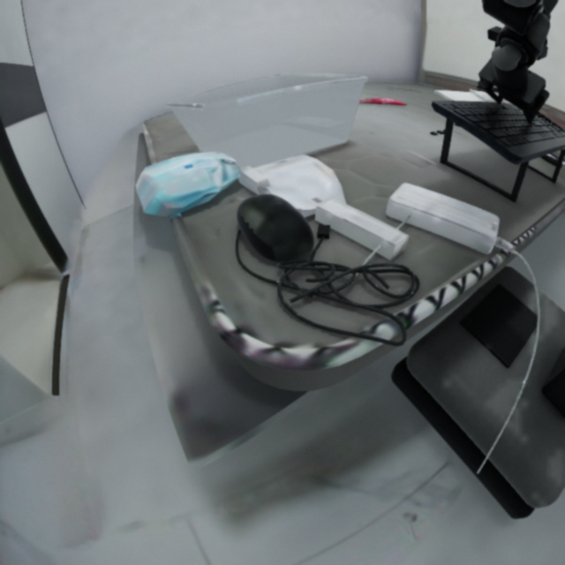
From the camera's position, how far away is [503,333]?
0.482 meters

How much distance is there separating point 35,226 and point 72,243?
24.5 centimetres

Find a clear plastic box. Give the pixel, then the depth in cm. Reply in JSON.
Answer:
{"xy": [287, 128], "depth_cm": 44.8}

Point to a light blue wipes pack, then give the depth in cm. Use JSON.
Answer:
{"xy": [184, 188], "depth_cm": 38.6}

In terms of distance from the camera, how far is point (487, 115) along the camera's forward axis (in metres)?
0.300

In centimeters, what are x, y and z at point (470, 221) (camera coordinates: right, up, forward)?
(22.8, 7.5, 29.3)

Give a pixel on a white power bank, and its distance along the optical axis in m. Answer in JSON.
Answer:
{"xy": [448, 218], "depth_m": 0.298}

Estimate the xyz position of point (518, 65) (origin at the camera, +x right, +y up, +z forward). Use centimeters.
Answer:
(33.0, 30.3, 21.9)

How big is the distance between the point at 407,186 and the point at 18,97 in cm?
132.4

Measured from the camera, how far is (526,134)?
28.0 cm

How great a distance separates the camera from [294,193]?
37.9cm

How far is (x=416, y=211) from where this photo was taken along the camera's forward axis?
1.039 ft

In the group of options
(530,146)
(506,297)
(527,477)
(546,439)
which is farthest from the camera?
(506,297)

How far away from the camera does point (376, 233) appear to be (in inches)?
11.47

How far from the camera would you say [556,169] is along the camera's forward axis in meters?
0.414

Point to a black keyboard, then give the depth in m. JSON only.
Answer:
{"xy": [511, 131], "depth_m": 0.269}

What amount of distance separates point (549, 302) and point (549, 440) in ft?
1.255

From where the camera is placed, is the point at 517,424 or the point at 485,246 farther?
the point at 517,424

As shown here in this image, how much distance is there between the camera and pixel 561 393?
329 mm

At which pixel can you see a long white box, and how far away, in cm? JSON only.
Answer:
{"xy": [347, 224], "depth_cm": 31.4}

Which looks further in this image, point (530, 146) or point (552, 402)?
point (552, 402)

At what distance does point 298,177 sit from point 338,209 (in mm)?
132
